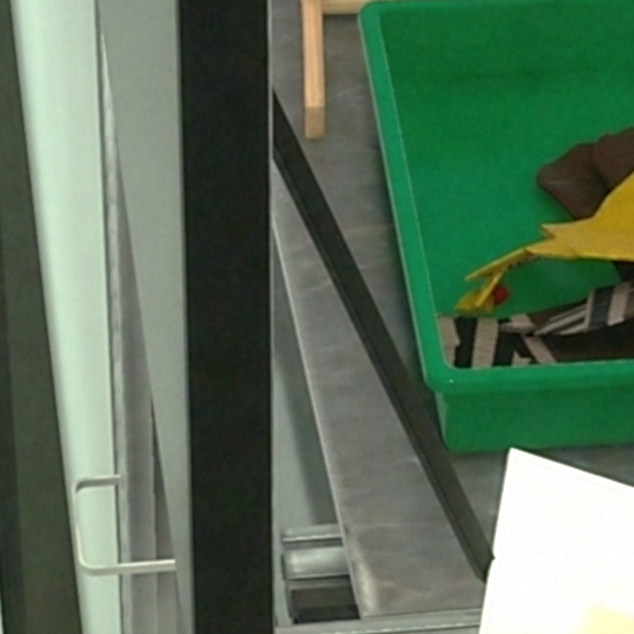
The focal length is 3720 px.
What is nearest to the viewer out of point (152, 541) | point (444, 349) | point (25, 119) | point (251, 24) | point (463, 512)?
point (251, 24)

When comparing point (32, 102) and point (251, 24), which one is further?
point (32, 102)

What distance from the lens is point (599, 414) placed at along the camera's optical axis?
2.026 m

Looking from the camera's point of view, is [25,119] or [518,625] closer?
[518,625]

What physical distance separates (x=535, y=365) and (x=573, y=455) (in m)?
0.066

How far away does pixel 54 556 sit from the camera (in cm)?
311.0

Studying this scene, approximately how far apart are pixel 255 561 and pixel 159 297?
8.6cm

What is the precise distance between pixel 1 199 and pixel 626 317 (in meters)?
1.514

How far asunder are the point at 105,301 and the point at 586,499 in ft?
0.660

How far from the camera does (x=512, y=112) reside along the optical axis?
2.284 metres

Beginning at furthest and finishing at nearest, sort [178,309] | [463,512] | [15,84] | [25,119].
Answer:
1. [15,84]
2. [25,119]
3. [463,512]
4. [178,309]

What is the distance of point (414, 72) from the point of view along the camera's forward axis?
2296mm

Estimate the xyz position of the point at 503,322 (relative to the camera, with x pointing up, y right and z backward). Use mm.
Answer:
(-3, 105, -2113)

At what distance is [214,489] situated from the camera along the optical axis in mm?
925

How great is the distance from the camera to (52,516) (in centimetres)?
314.8

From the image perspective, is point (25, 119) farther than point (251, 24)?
Yes

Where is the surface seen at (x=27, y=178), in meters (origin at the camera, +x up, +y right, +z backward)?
(0.132, -0.275, -3.528)

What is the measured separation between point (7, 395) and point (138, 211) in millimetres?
1713

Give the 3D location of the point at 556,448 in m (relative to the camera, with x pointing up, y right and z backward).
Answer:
(-0.072, 0.131, -2.039)

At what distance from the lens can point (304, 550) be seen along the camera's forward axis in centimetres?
199.3

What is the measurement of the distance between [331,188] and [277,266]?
15.4cm

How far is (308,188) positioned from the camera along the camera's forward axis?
1190 mm

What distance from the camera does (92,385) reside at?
5.368 ft
